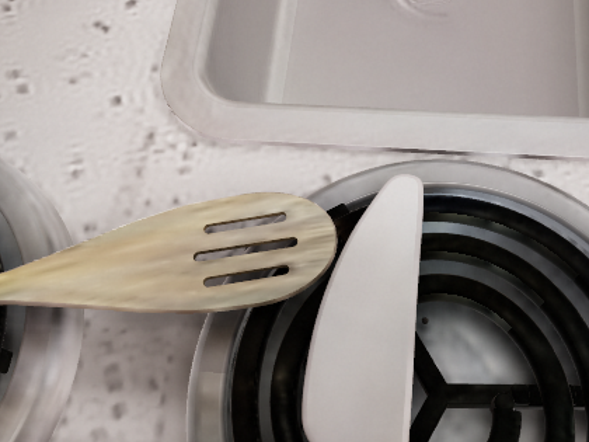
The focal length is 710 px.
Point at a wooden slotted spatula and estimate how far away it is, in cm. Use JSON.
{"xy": [168, 277], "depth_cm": 18.5}
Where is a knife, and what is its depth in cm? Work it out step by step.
Pixel: (382, 261)
Edges: (310, 347), (414, 346)
Apparent size = √((414 − 310)² + (347 − 346)²) = 104 px
True size ≈ 2.5 cm
Distance from the camera = focal length × true size ÷ apparent size = 710 × 2.5 ÷ 104 = 17.1 cm
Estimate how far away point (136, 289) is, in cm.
18.3
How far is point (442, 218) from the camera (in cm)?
19.3
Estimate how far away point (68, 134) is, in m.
0.231
